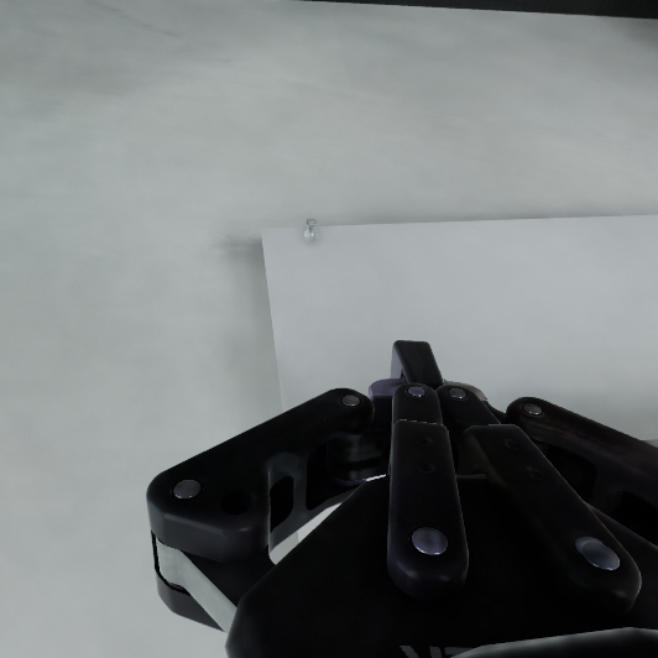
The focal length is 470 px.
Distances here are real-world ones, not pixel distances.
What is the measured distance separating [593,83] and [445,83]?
0.27 metres

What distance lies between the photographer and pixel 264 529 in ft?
0.27

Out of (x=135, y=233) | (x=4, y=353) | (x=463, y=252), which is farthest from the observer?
(x=135, y=233)

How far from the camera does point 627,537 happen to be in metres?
0.08

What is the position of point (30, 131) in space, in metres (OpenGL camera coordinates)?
(-0.347, 0.229, -0.553)

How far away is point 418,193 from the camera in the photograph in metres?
0.52

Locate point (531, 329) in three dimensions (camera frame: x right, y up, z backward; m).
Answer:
(0.153, -0.001, -0.351)

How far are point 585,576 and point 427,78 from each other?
0.81 m

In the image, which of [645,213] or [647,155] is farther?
[647,155]

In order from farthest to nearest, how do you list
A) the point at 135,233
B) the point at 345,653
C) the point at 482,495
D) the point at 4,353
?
the point at 135,233
the point at 4,353
the point at 482,495
the point at 345,653

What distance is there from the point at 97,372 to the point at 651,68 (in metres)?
1.06

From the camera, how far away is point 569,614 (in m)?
0.07

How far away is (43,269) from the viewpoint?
1.324ft

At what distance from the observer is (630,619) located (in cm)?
6.6

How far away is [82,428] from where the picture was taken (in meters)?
0.31

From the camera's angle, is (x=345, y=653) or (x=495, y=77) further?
(x=495, y=77)

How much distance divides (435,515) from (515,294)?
1.092 ft

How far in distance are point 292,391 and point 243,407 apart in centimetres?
4.7

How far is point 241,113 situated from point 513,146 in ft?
1.17

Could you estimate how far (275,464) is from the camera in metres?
0.10

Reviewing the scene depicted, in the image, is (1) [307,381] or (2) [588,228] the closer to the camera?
(1) [307,381]

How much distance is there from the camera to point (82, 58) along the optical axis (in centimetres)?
70.1

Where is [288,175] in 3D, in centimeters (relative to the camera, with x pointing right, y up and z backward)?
(-4.5, 17.1, -52.5)
